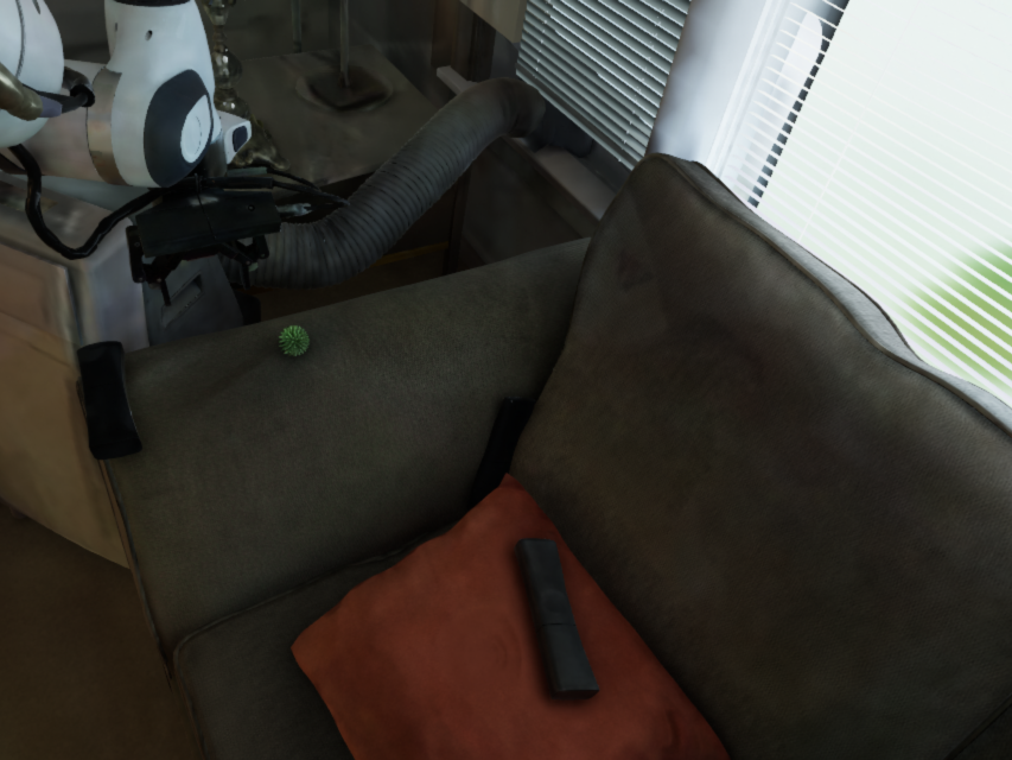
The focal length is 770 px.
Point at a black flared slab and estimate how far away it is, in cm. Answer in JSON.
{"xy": [113, 415], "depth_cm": 88.6}
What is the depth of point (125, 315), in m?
1.040
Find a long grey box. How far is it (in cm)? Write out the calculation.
Position in the image: (562, 670)
Edges: (528, 537), (576, 699)
Span in the image = √((576 - 528)² + (699 - 537)²) = 169 px
Physical span ≈ 19.1 cm
Depth = focal length × physical span / span in the image = 770 × 19.1 / 169 = 87.0 cm
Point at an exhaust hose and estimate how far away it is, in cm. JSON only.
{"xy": [516, 105], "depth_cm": 163.7}
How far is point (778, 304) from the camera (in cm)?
89.0
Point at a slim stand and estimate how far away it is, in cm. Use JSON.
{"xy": [337, 96], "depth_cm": 182.6}
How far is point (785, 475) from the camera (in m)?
0.851
